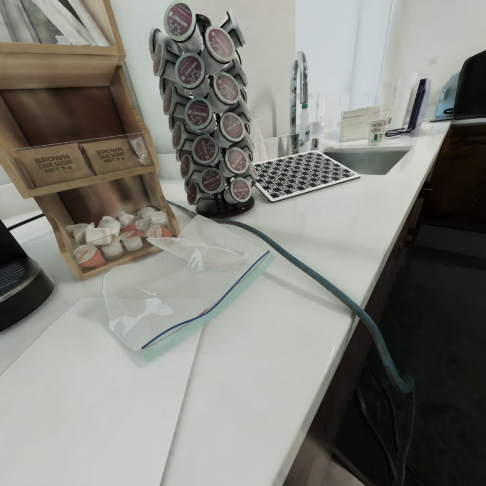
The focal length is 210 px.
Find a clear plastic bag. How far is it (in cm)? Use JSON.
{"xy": [185, 277], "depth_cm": 25.3}
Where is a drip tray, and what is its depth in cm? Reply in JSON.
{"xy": [13, 313], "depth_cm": 24.6}
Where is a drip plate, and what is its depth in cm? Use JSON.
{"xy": [12, 277], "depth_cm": 27.5}
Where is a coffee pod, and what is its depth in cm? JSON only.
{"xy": [160, 49], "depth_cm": 33.3}
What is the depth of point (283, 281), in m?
0.259
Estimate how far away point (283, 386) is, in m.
0.158
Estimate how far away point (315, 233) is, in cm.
35.2
